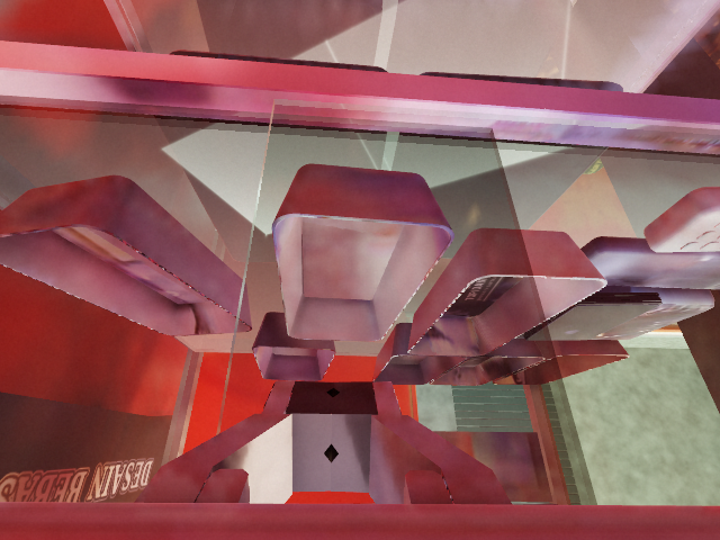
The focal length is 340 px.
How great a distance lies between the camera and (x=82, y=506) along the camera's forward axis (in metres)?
0.033

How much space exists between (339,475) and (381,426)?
0.016 meters

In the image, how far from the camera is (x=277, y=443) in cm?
6.2

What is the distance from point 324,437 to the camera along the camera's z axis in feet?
0.220

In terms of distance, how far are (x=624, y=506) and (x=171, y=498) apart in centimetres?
5.5

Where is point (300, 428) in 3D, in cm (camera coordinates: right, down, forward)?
(-1.2, 3.6, 6.7)

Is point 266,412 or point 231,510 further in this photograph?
point 266,412

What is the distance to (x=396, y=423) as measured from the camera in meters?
0.064

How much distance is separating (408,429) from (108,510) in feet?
0.151

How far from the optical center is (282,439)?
2.51 inches

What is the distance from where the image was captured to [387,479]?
62 millimetres

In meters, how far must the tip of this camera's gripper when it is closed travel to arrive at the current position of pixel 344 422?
0.020

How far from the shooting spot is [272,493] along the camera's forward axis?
0.062m

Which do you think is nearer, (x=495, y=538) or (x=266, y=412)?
(x=495, y=538)

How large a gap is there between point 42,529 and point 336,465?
0.161 feet

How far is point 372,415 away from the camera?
6.6cm

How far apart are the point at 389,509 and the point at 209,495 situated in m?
0.026

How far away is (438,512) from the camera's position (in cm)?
3.5

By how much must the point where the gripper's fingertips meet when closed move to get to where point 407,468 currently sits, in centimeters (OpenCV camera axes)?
(1.5, -0.2, -2.9)

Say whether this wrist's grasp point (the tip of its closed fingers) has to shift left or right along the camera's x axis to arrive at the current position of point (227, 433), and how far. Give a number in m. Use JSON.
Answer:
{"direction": "left", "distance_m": 0.017}

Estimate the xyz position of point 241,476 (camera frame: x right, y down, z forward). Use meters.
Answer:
(-0.018, 0.033, 0.047)

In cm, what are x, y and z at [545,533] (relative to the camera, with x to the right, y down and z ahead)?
(1.8, 2.7, 3.2)
